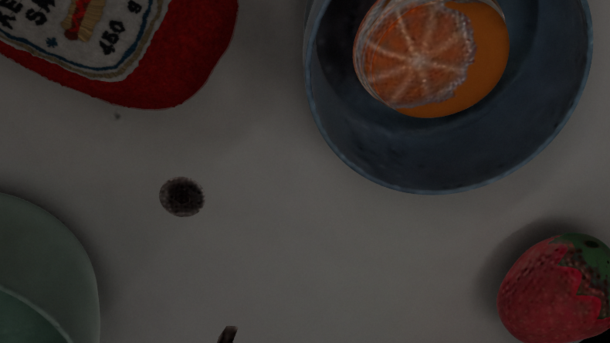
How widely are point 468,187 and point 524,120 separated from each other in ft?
0.134

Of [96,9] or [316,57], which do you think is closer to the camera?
[96,9]

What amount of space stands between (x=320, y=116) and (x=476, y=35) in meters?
0.069

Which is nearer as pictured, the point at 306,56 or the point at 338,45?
the point at 306,56

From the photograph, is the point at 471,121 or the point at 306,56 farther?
the point at 471,121

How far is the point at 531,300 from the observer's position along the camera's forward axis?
17.15 inches

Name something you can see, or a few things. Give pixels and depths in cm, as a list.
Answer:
- orange slice (411,55): 36.1 cm
- pinkish red berry (586,275): 42.7 cm

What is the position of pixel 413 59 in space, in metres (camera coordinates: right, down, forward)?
(0.042, -0.044, 0.362)

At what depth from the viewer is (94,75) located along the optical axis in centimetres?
33.0

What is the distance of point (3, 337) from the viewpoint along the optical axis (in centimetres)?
45.2

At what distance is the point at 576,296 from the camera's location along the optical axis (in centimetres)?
42.6

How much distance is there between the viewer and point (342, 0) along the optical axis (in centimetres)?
39.5

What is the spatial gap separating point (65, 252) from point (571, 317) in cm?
23.1

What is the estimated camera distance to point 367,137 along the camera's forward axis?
0.400 meters

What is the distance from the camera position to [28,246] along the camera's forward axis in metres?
0.380

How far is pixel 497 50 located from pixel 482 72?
10mm

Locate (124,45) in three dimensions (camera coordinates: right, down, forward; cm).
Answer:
(-6.4, -4.4, 32.2)

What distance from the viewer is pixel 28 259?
37.2 centimetres
